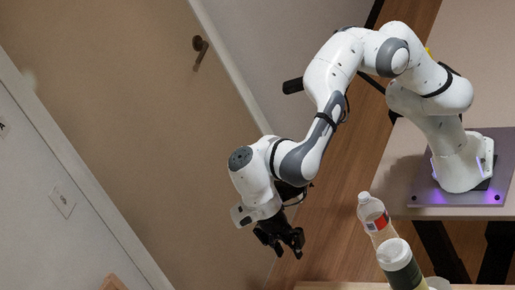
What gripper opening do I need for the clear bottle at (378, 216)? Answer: 0.06 m
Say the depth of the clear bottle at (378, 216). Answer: 2.77 m
